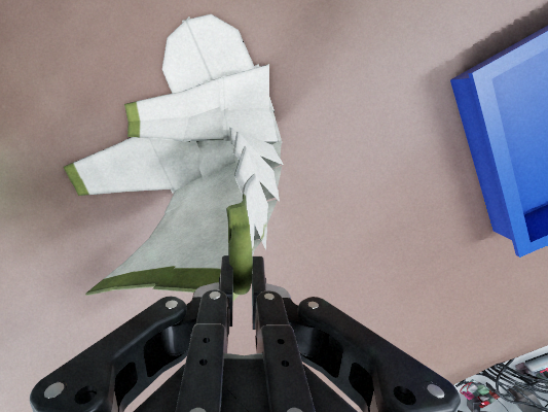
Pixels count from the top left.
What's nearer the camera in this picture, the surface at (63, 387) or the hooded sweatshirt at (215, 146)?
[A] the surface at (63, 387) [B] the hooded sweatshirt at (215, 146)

A

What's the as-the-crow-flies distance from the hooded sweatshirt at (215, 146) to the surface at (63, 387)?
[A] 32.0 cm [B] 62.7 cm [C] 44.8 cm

C

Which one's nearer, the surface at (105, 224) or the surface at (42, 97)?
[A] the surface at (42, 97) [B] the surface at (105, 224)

A

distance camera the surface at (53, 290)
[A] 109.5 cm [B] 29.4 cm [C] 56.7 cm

C

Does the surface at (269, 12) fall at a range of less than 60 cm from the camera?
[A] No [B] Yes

B

